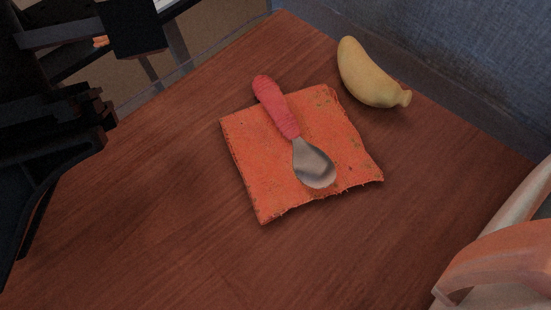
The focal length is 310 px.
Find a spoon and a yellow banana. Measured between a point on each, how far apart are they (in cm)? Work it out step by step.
Spoon: pixel (319, 163), depth ≈ 25.1 cm
Yellow banana: pixel (352, 68), depth ≈ 27.3 cm
Difference across the image ≈ 8.9 cm
Depth difference = 27.3 - 25.1 = 2.2 cm
Straight-line distance = √(difference across the image² + depth difference²) = √(8.9² + 2.2²) = 9.2 cm
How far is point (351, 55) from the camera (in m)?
0.28
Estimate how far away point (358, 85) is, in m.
0.27
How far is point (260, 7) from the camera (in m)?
1.47
